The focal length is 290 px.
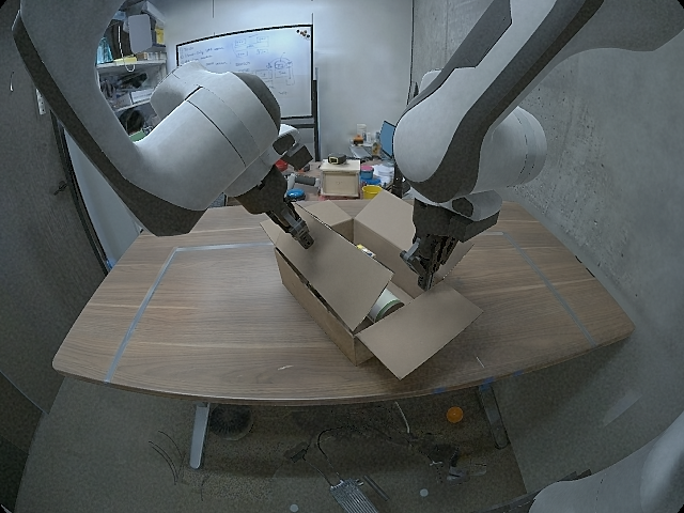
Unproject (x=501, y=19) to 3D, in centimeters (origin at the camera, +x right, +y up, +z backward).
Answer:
(10.5, 15.6, -12.6)

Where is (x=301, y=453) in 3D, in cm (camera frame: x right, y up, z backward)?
(-12.8, -63.1, -77.9)

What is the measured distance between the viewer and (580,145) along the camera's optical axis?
2.188 ft

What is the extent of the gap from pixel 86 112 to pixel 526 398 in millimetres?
1454

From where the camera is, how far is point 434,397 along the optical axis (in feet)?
4.181

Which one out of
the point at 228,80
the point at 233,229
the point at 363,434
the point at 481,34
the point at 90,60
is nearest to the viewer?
the point at 90,60

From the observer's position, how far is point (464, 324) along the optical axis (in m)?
0.427

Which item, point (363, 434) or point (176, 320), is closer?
point (176, 320)

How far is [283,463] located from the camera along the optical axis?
101.2 cm

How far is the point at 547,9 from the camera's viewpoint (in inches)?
3.82

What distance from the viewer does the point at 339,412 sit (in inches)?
48.42

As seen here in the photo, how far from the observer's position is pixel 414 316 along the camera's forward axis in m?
0.447

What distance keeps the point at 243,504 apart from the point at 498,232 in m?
1.427

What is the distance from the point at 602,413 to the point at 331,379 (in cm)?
87.5

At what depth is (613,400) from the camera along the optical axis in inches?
20.29

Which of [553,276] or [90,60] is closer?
[90,60]

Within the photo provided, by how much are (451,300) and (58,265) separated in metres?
2.180
